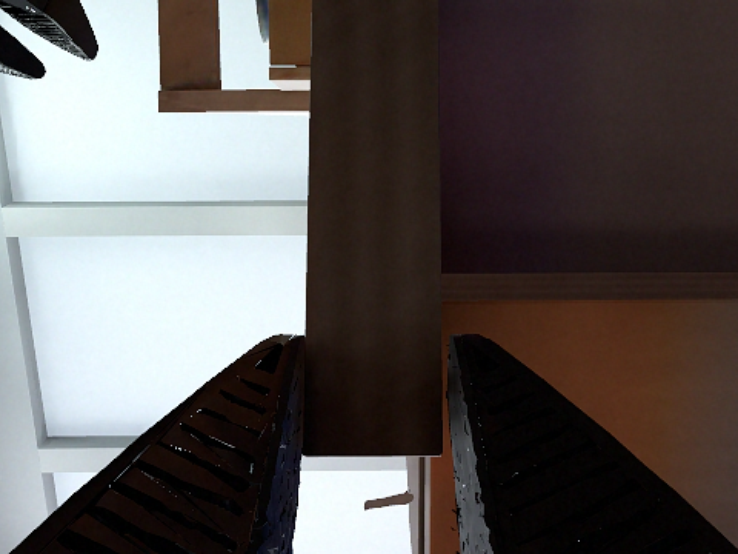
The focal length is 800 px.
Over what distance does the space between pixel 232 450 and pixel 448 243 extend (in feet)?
0.310

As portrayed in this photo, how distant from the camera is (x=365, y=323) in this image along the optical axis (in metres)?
0.100

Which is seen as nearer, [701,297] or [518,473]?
[518,473]

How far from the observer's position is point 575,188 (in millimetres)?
166

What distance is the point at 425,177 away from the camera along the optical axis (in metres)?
0.103

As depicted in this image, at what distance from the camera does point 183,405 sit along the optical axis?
0.293ft

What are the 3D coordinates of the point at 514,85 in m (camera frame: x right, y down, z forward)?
(0.029, -0.038, 0.160)

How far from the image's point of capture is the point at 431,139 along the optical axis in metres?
0.104

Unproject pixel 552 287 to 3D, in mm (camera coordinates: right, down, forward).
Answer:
(37, 2, 162)

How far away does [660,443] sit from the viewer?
0.164 meters

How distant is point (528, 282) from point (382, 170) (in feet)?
0.234

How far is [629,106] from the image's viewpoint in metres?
0.160

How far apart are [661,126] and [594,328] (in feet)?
0.143

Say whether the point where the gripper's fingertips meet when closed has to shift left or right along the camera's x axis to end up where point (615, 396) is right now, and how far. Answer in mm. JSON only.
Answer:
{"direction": "right", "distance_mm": 49}

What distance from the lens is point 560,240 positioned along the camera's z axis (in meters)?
0.169

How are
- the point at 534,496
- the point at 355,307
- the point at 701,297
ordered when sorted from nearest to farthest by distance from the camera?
1. the point at 534,496
2. the point at 355,307
3. the point at 701,297

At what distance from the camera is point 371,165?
0.338ft

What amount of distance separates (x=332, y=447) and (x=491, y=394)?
0.068 feet

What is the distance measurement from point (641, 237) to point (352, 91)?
0.089m

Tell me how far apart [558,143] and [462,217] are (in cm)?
2.5

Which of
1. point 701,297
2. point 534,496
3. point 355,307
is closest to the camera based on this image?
point 534,496

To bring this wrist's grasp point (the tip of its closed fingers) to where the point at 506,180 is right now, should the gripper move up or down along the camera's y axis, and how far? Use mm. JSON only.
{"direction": "up", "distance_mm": 29}

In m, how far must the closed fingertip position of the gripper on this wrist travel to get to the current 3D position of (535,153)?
0.075

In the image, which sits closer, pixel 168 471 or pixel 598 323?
pixel 168 471

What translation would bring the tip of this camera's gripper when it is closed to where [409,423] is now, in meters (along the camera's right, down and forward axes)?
(0.004, 0.008, -0.008)

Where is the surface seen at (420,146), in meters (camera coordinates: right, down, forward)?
(0.007, -0.017, 0.103)

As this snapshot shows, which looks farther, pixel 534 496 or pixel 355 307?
pixel 355 307
